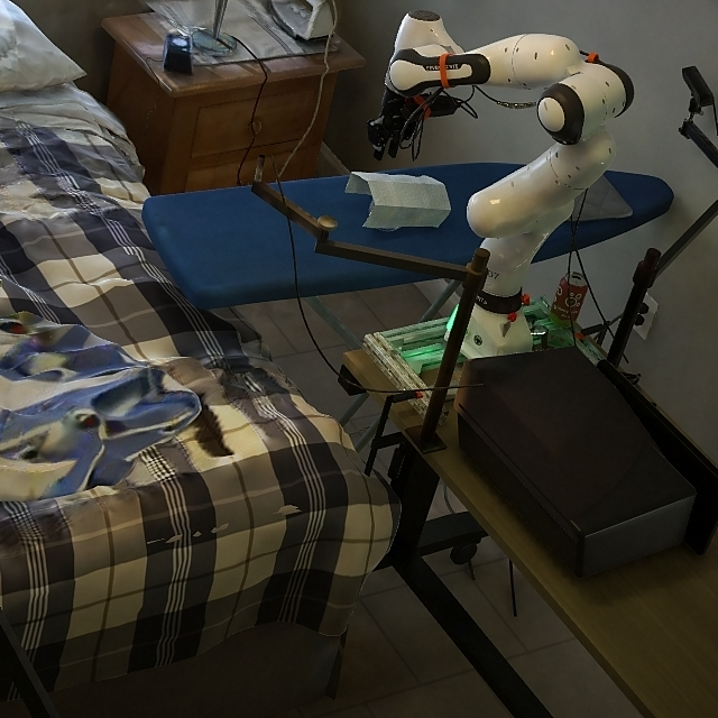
How far from the camera would you say the cloth at x=388, y=209 is? 13.9 ft.
Can you tell me whether the black alarm clock at x=183, y=45 or the large black box at x=591, y=425 is closer to the camera? The large black box.
Tell me the distance from the viewpoint to pixel x=532, y=324. 13.7 ft.
Estimate, in the real 3D scene, the distance from the large black box at x=591, y=425 to pixel x=333, y=572. 2.1 ft.
